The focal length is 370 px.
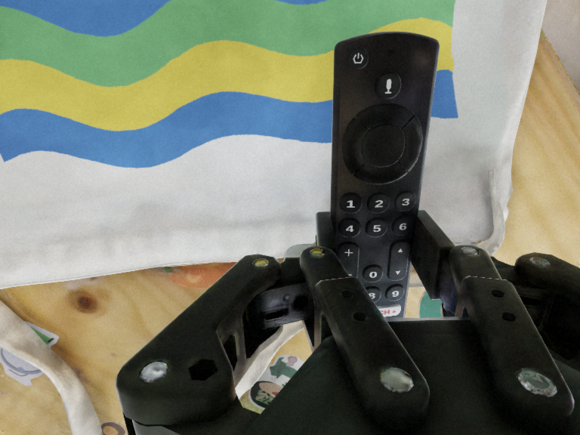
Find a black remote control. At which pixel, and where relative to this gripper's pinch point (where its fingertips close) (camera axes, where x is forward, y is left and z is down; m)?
[405,78], offset (-0.038, -0.005, -0.054)

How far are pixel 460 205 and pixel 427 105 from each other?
0.315ft

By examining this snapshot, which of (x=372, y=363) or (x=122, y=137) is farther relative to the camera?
(x=122, y=137)

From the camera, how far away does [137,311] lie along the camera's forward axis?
10.09 inches

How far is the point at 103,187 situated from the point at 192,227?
5.6 centimetres

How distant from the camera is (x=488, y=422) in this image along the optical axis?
6.5 cm

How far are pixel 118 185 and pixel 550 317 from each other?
215 mm

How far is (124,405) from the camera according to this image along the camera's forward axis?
0.240ft

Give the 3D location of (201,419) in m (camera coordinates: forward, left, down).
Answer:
(0.073, 0.018, 0.040)

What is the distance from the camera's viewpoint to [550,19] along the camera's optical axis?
3.357ft

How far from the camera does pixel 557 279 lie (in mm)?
103

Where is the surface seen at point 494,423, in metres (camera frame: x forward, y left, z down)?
(0.065, -0.036, 0.036)

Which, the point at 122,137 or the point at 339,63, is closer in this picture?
the point at 339,63

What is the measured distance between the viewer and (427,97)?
0.13 metres

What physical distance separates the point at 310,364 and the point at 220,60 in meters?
0.15

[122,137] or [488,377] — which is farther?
[122,137]

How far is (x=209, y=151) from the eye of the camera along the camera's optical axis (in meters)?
0.20

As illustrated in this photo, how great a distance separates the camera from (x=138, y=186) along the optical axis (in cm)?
21.4
